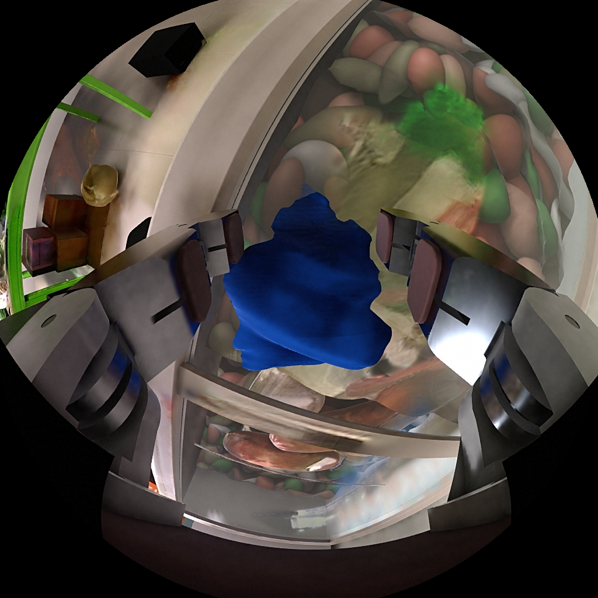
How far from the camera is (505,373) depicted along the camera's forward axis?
0.027 m

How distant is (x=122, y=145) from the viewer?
0.798 metres

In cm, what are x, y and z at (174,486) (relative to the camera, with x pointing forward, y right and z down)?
(32.2, -31.5, 47.5)

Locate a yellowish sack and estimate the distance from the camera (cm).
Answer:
[97,174], 70.4 cm

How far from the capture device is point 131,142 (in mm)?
800

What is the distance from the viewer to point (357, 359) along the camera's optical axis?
13.9cm

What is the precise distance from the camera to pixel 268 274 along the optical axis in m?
0.140

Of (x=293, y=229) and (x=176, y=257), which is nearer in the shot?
(x=176, y=257)

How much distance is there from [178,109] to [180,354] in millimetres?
1487

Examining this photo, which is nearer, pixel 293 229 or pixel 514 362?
pixel 514 362

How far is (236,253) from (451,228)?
0.396ft

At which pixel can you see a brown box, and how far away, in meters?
(74, 210), 0.796 meters

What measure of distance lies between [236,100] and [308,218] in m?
0.129

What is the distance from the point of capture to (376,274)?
141mm

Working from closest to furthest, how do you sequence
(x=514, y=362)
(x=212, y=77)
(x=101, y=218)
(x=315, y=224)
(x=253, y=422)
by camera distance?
(x=514, y=362), (x=315, y=224), (x=253, y=422), (x=212, y=77), (x=101, y=218)

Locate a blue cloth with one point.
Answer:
[306, 298]

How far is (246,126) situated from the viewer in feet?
0.422

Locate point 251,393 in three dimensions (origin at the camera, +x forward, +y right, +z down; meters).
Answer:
(0.221, -0.053, 0.107)

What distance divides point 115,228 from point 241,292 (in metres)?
1.482

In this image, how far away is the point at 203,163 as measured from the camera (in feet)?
0.456
